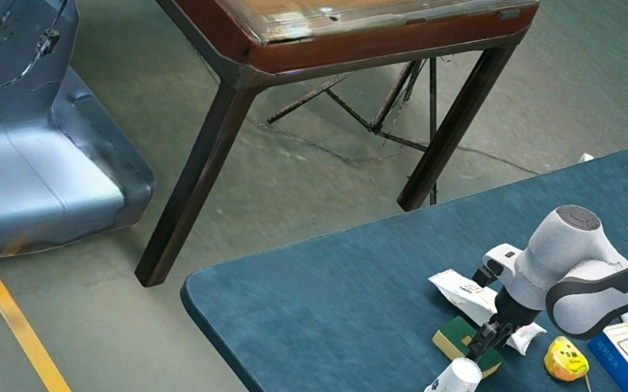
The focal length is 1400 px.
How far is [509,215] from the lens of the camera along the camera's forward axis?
2801mm

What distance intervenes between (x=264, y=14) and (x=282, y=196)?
0.892m

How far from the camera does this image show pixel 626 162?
3.139m

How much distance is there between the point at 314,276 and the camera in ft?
7.958

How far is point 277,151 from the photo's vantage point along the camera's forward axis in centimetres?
393.2

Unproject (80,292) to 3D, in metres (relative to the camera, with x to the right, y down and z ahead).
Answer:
(-0.539, 0.222, 3.230)

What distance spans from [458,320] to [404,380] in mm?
181

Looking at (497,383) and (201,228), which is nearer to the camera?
(497,383)

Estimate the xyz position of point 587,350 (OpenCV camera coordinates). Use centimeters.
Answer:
(50.1, 28.3, 258.3)

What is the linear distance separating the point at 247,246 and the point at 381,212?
1.634ft

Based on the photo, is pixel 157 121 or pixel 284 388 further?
pixel 157 121

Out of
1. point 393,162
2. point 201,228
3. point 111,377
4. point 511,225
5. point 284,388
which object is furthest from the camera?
point 393,162

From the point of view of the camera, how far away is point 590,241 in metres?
2.195

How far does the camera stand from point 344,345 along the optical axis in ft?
7.638

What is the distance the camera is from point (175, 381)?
3147 millimetres

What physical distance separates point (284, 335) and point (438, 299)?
1.173 feet

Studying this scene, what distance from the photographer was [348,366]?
7.531ft
